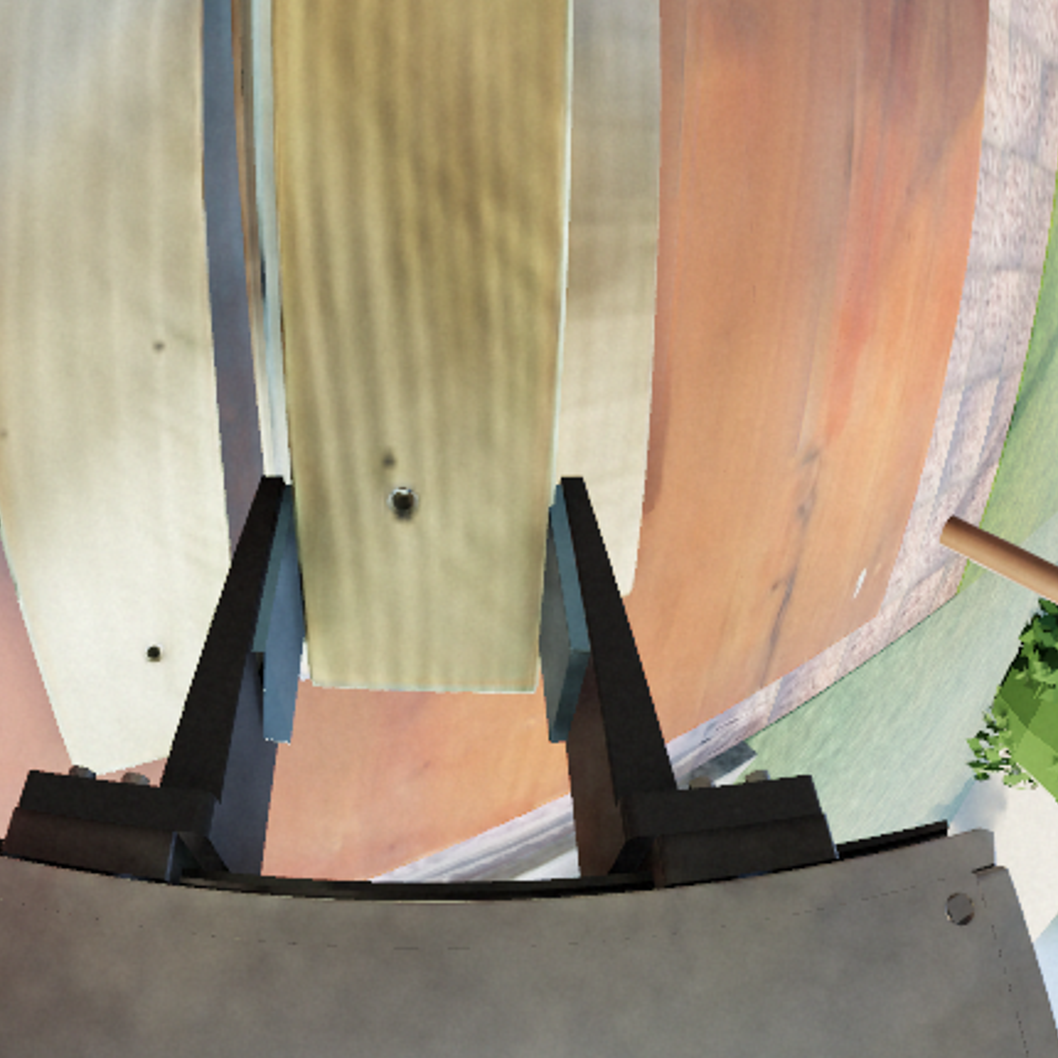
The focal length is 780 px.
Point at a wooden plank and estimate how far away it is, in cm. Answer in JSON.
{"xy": [449, 365], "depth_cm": 12.7}
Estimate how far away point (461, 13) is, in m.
0.106
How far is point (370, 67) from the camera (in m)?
0.109
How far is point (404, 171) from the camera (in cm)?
11.5
